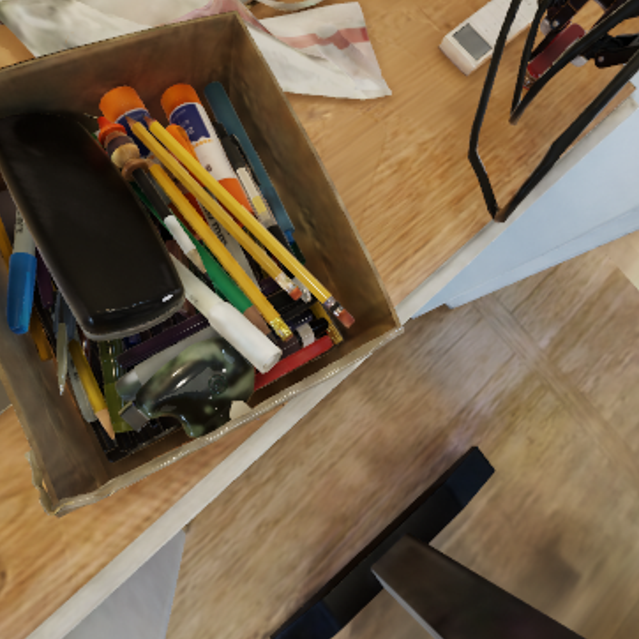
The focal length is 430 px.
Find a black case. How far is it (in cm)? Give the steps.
Pixel: (50, 168)
Edges: (34, 243), (135, 192)
Size in pixels = √((135 − 34)² + (243 − 192)²) = 113 px
True size ≈ 6.3 cm
Depth = focal length × true size ÷ size in pixels = 430 × 6.3 ÷ 113 = 24.0 cm
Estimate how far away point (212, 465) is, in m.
0.310
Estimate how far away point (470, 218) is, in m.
0.394
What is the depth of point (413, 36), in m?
0.427
